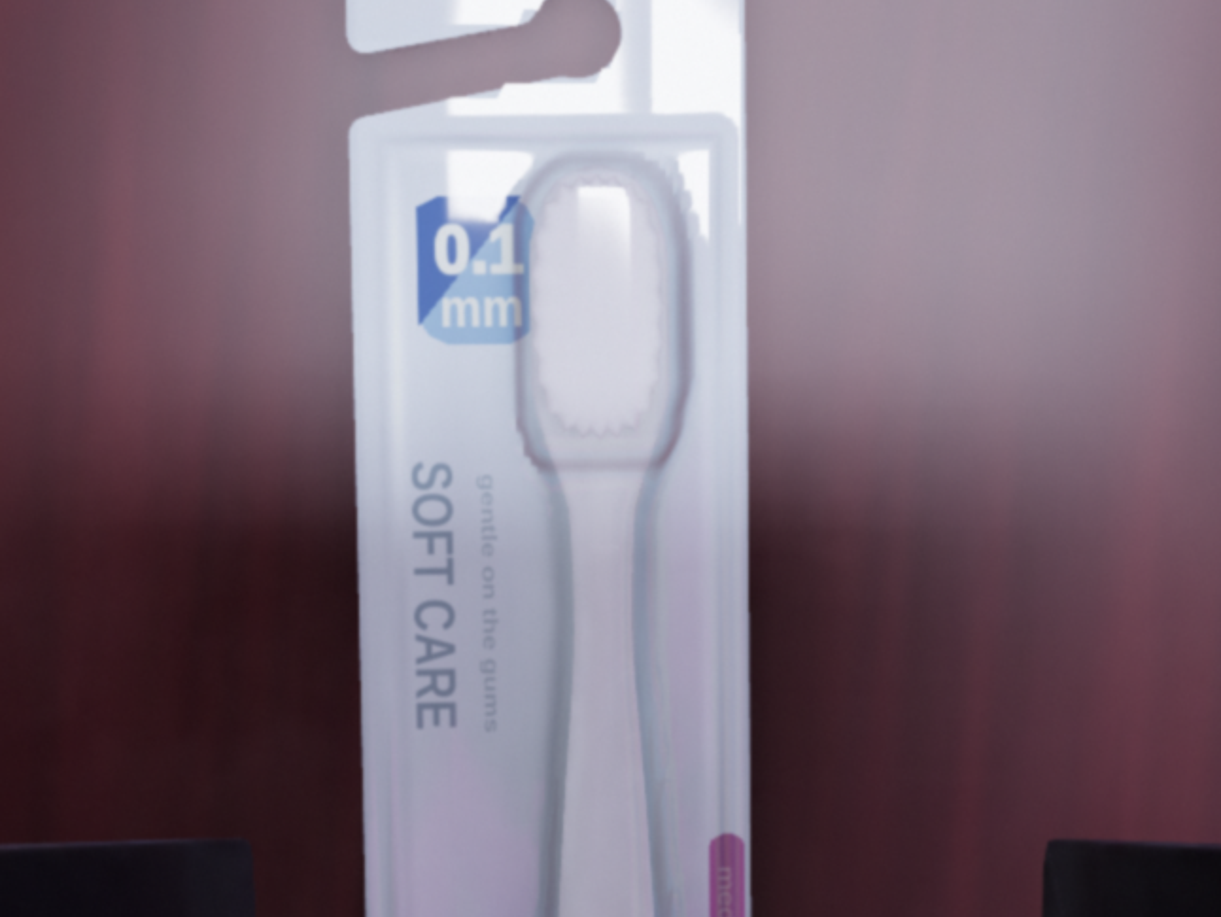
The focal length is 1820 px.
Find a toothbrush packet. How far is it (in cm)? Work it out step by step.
Location: (515, 363)
Opposite edges: (355, 396), (746, 393)
Size in the image = √((746 − 355)² + (396 − 393)²) = 391 px
Real size ≈ 4.0 cm
Depth = focal length × real size / size in the image = 1820 × 4.0 / 391 = 18.6 cm
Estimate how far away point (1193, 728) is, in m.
0.194
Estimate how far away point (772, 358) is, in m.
0.189
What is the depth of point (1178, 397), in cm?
19.1
